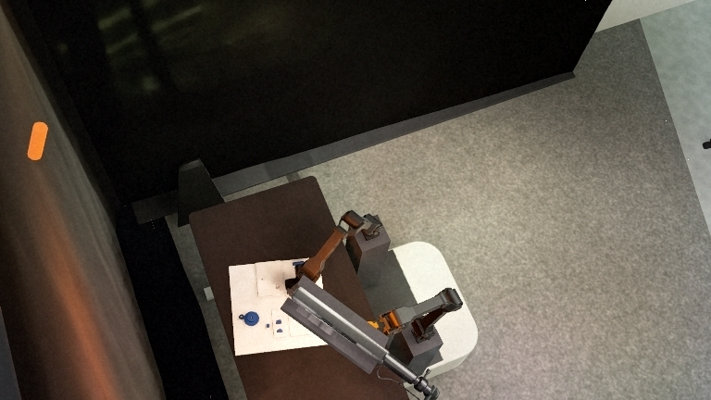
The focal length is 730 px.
- How far from the studio light at pixel column 338, row 317 is the spot at pixel column 584, row 351?
- 2.09 m
- Find the depth of the spot at pixel column 505, row 373.
- 3.86 m
- what is distance of the studio light at pixel column 338, row 317 to the camera
- 2.37 m
- What's the camera's distance to the spot at pixel column 478, row 238?
- 4.20 m
